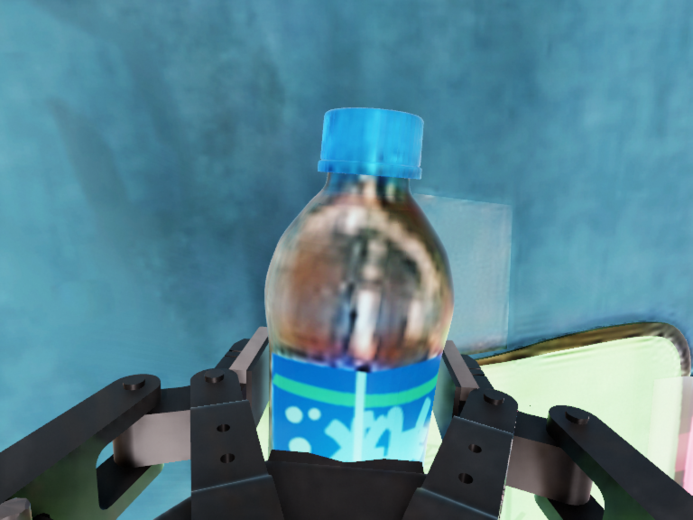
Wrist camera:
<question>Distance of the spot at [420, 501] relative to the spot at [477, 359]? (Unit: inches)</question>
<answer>approximately 7.0 inches</answer>
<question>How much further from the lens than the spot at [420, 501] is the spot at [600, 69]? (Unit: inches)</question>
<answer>approximately 5.7 inches</answer>
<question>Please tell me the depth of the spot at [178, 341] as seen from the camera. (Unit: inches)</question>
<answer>approximately 7.8 inches</answer>
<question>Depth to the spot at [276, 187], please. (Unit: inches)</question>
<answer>approximately 7.5 inches</answer>
